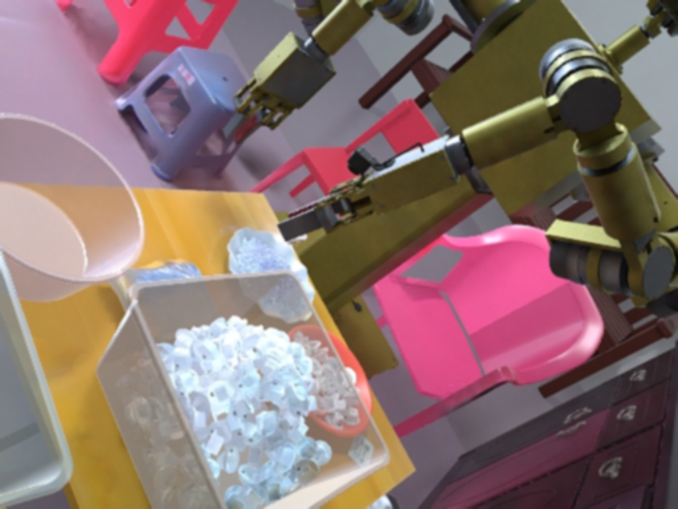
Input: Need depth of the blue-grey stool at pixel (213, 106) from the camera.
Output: 1.79 meters.
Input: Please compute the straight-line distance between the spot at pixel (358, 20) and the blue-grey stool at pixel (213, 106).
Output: 0.92 meters.
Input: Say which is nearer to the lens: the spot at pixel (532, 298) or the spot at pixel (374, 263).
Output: The spot at pixel (374, 263).
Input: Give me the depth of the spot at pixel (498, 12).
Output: 1.19 meters.
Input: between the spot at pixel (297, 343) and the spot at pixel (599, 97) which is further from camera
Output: The spot at pixel (297, 343).
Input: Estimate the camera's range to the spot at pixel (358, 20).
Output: 0.95 meters.
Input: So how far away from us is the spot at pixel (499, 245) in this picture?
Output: 2.02 meters.
